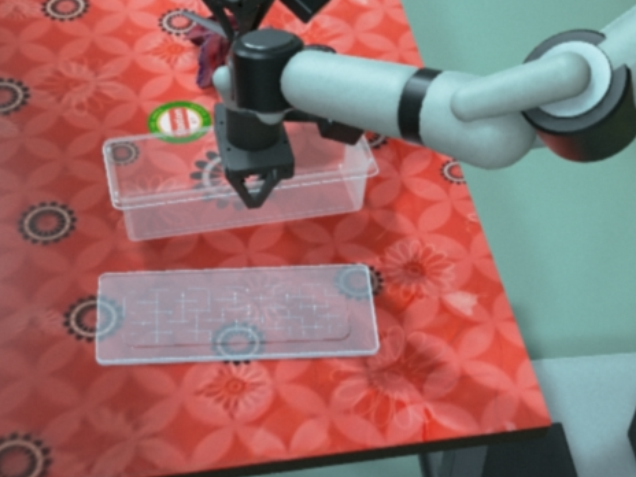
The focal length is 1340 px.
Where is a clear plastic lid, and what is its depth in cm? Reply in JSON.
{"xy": [298, 320], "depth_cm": 138.6}
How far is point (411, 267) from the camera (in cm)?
143.7
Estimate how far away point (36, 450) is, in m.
1.284
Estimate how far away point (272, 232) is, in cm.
147.4
